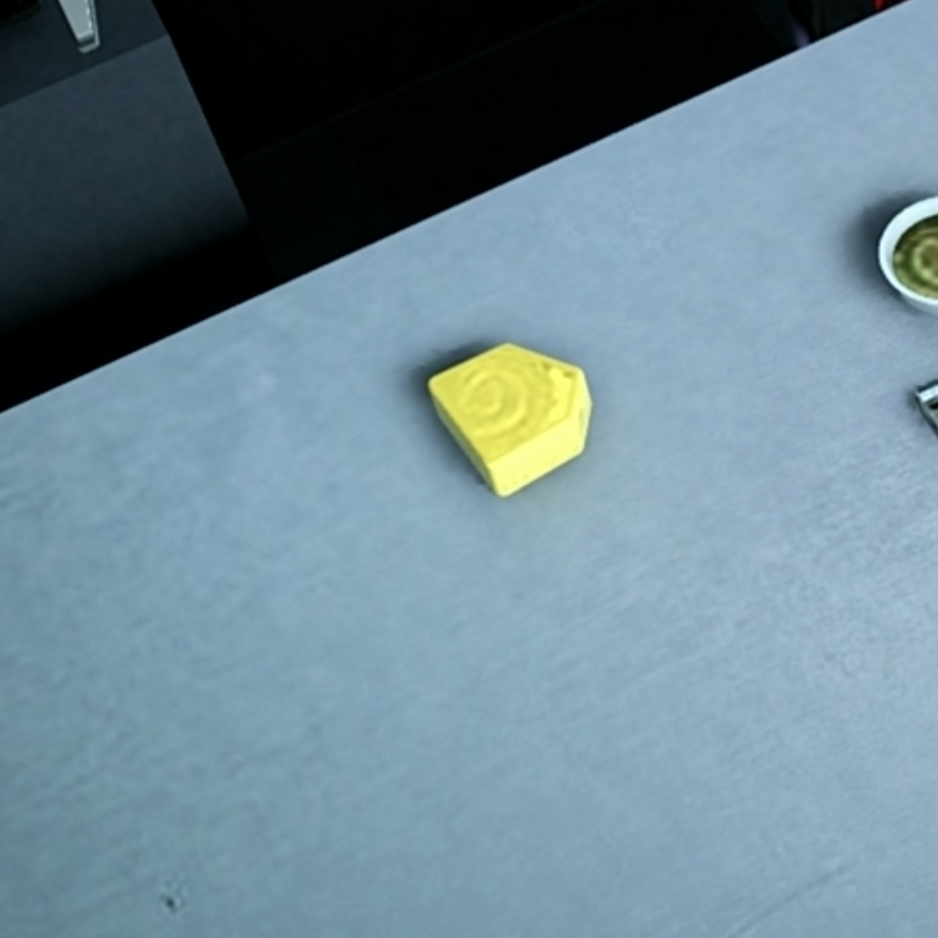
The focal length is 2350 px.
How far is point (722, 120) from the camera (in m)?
0.791
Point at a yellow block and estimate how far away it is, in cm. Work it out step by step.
Location: (547, 418)
Endpoints: (458, 443), (582, 371)
Size in pixels = sqrt((582 - 458)^2 + (443 - 371)^2) = 143 px
True size ≈ 4.4 cm
Depth = focal length * true size / size in pixels = 2350 * 4.4 / 143 = 72.3 cm
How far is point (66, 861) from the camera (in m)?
0.662
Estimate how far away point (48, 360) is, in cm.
94.8
